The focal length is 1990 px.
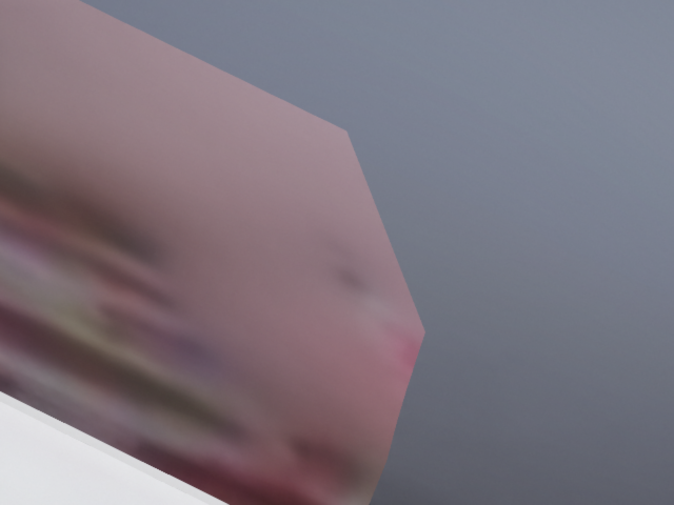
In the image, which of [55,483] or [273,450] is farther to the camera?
[273,450]

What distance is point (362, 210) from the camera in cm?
95.4

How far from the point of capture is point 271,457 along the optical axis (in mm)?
734

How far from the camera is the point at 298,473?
28.80 inches

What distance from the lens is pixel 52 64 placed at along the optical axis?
3.074ft

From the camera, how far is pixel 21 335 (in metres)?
0.736

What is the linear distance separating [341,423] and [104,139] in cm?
20.6

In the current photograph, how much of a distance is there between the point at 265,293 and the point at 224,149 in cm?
12.9

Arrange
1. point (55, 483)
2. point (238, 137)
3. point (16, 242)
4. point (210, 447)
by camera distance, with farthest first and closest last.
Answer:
point (238, 137)
point (16, 242)
point (210, 447)
point (55, 483)

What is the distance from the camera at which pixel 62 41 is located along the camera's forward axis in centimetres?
96.3

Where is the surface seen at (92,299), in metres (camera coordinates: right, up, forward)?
(-0.096, -0.018, 0.775)

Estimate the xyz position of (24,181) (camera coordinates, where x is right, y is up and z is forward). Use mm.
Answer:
(-130, 30, 830)

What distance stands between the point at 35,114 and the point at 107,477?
0.767m

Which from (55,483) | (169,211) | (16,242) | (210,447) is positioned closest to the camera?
(55,483)

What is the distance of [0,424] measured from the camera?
0.132 m

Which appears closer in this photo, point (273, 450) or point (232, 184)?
point (273, 450)

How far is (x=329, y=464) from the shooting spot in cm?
74.0

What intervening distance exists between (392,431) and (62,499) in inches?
25.42

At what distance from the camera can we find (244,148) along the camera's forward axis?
3.130ft

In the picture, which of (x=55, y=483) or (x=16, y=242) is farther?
(x=16, y=242)

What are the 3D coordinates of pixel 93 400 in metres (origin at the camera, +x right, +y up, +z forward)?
(-0.089, -0.054, 0.724)

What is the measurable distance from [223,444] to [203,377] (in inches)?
1.47

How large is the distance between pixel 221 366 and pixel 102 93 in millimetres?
215
